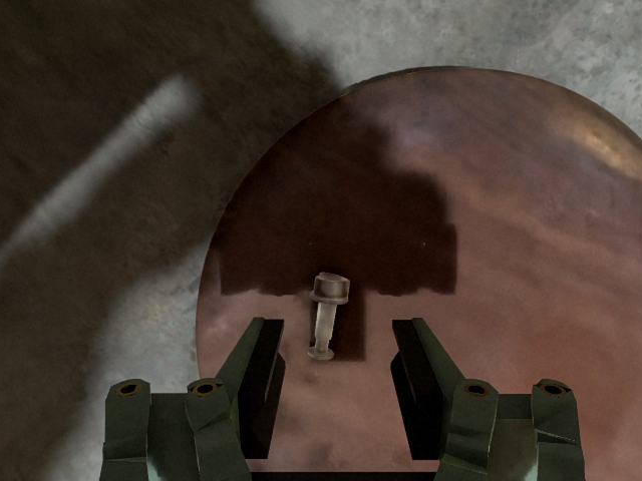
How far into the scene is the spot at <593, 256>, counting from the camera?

I'd estimate 0.227 m.

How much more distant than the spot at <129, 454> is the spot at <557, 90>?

0.130 m.

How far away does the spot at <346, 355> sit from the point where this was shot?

Somewhere near 0.234 m.

